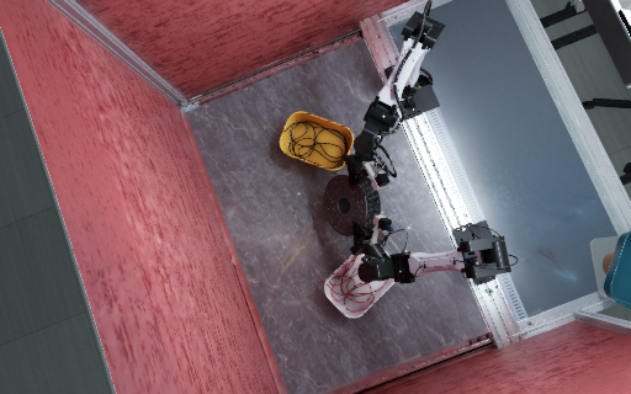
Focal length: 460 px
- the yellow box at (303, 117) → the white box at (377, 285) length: 0.64 meters
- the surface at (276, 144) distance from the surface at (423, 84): 0.57 meters
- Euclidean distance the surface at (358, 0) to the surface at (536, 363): 1.24 meters
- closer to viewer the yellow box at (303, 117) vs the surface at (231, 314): the surface at (231, 314)
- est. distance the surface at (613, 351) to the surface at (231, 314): 1.02 meters
